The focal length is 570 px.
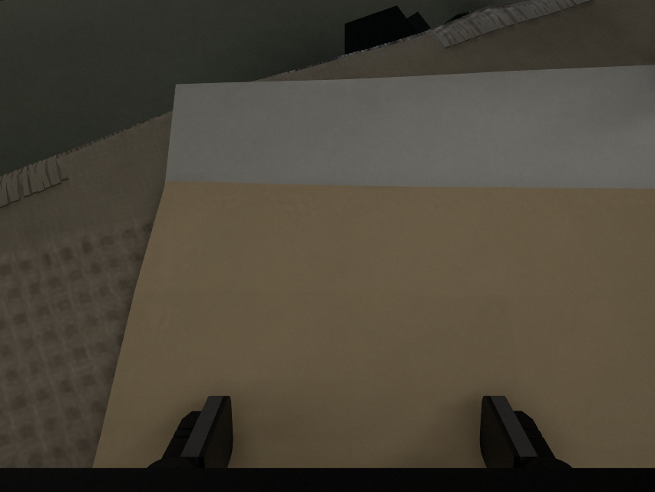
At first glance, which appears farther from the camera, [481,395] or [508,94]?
[508,94]

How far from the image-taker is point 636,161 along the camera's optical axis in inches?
10.23

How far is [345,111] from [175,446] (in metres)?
0.17

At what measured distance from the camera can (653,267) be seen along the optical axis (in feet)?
0.75

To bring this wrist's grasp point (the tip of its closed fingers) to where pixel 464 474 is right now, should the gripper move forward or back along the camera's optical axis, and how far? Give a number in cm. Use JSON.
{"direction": "back", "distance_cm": 15.8}

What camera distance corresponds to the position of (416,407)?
0.667 ft

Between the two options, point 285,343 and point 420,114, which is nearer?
point 285,343

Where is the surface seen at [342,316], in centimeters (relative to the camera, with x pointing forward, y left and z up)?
(22.0, -0.6, -2.7)

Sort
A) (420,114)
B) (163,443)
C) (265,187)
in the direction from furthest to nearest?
1. (420,114)
2. (265,187)
3. (163,443)

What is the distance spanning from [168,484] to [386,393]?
16.9 cm

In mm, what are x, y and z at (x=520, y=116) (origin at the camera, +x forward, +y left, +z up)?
(274, -93, 62)

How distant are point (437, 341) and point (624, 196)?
11.1 centimetres

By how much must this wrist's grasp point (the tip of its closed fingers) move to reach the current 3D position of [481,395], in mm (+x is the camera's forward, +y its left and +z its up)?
(3, -45, 4)

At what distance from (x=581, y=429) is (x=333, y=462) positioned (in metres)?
0.09

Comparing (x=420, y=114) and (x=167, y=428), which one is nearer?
(x=167, y=428)

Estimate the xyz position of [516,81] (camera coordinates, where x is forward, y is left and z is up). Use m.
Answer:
(0.287, -0.095, 0.083)

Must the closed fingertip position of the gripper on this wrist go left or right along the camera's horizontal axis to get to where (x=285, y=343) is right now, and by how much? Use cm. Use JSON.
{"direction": "left", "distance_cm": 2.6}

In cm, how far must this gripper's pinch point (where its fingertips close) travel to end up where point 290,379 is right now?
2.6

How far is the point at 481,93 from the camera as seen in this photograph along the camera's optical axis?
284 mm

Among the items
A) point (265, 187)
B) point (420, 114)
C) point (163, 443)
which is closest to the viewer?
point (163, 443)

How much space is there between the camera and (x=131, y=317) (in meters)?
0.22

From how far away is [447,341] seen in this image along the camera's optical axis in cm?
21.4

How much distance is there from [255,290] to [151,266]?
0.144 feet

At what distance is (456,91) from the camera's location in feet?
0.93

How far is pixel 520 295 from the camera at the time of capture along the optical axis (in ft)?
0.73

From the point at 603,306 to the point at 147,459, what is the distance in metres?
0.18

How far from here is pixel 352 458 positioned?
196 mm
